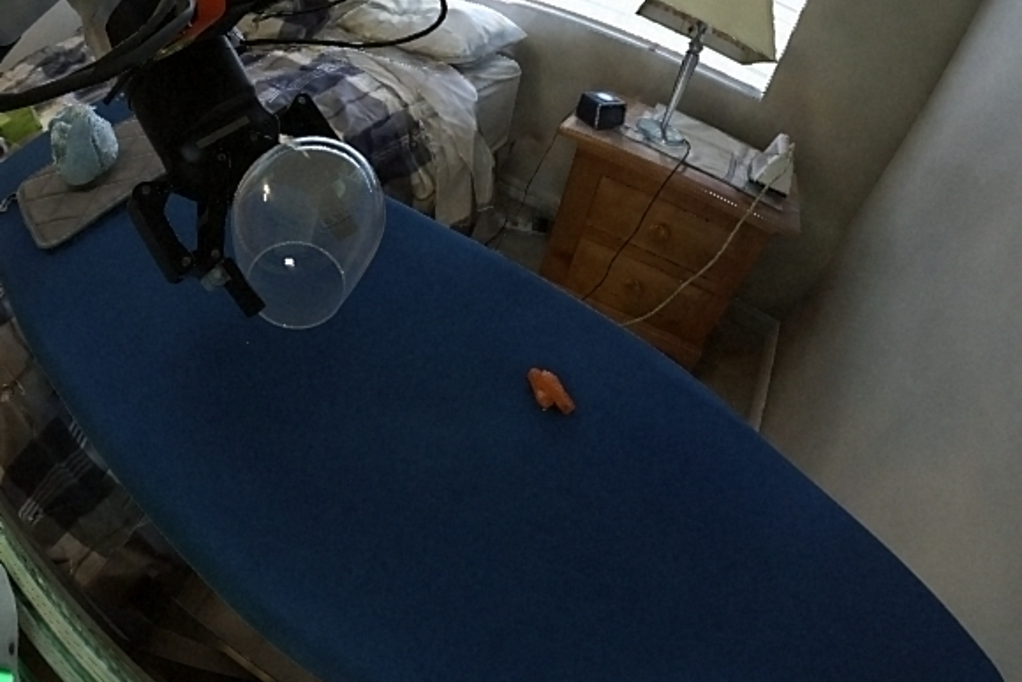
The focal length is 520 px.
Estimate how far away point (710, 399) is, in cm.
40.0
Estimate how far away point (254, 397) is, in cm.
31.5
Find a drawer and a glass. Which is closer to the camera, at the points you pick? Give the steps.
Drawer: at (589, 265), depth ≈ 149.3 cm
Glass: at (293, 203), depth ≈ 22.5 cm
Comparison: 22.5 < 149.3
Answer: glass
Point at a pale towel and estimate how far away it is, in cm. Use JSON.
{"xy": [74, 154], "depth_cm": 34.6}
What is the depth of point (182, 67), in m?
0.203
